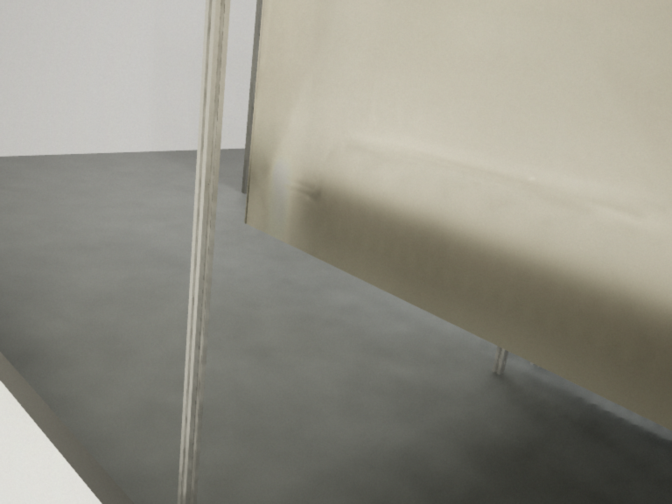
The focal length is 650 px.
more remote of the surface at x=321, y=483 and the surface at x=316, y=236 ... The surface at x=321, y=483.
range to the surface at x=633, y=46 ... 67.4 cm.
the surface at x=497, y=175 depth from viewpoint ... 81.4 cm.
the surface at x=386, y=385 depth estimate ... 198.5 cm.
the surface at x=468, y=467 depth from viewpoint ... 164.2 cm.
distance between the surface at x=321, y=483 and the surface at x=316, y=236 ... 70.9 cm.
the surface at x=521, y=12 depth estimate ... 76.2 cm.
